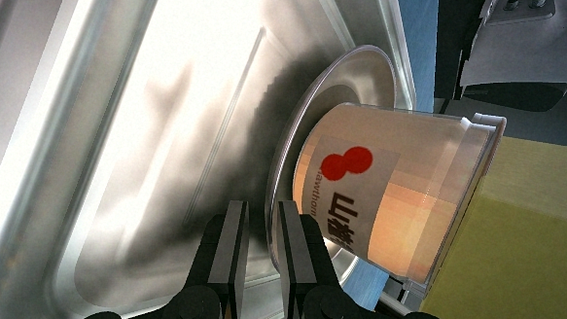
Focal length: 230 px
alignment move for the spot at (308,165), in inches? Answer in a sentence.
Lining the jaws up with the spot at (308,165) requires a translation of 0.8 inches to the right and 0.5 inches up.

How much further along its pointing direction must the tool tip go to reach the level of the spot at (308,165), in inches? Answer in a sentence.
The approach-axis offset between the TCP and the spot at (308,165) is 1.1 inches.

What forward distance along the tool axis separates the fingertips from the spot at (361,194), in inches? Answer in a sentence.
Counting only the direction the gripper points, the spot at (361,194) is ahead of the jaw tips by 0.3 inches.

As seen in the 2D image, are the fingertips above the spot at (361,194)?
No.

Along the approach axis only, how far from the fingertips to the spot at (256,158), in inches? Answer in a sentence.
Moving straight along its axis, the tool tip reaches the level of the spot at (256,158) after 0.9 inches.

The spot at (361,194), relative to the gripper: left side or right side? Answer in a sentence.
To grasp the spot at (361,194), the jaws have to slide right.

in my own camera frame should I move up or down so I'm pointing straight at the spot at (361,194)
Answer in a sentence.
In the wrist camera image, pointing straight at the spot at (361,194) requires the gripper to move up.

